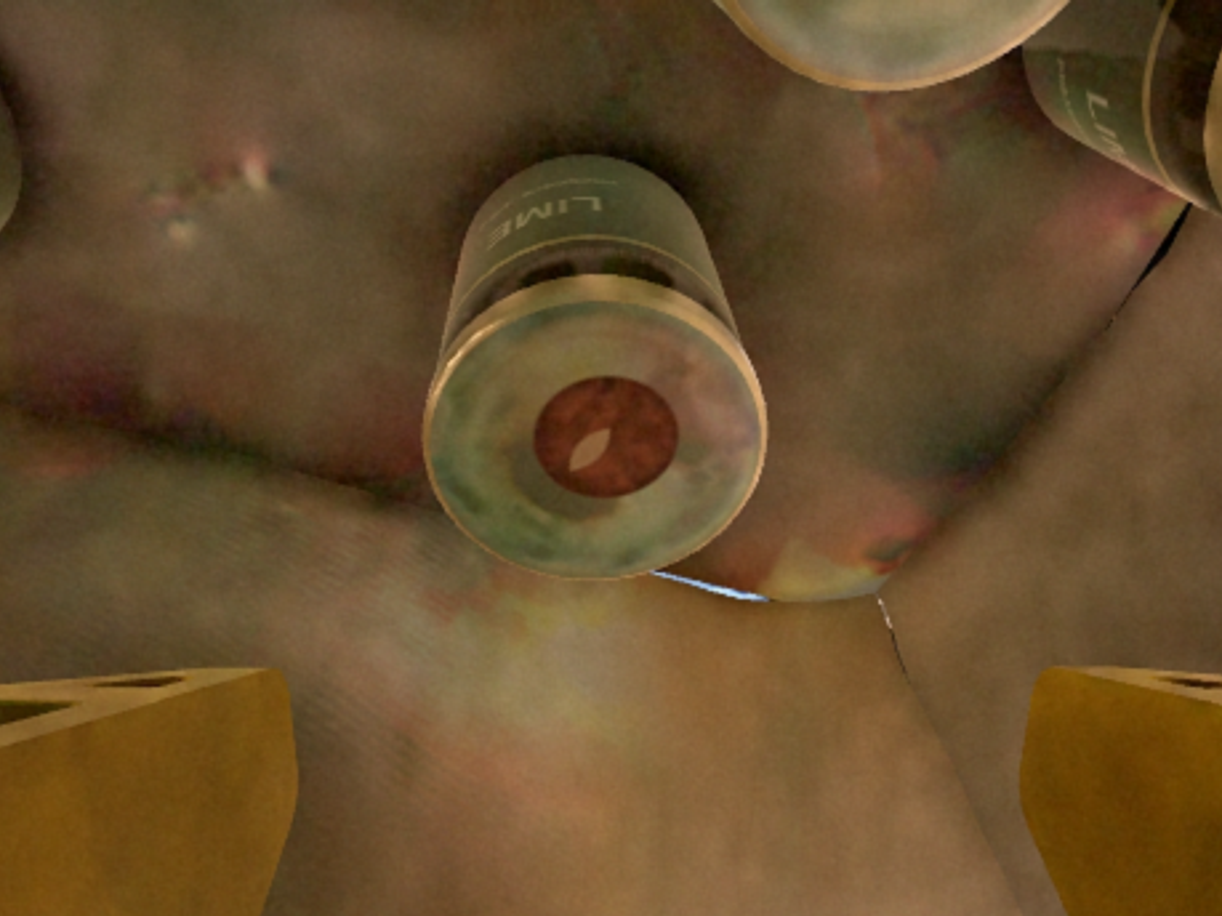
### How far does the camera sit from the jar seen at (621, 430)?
The z-distance from the camera to the jar seen at (621, 430) is 5.0in.

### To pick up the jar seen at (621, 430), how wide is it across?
From the image, the width of the jar seen at (621, 430) is estimated at 1.9in.

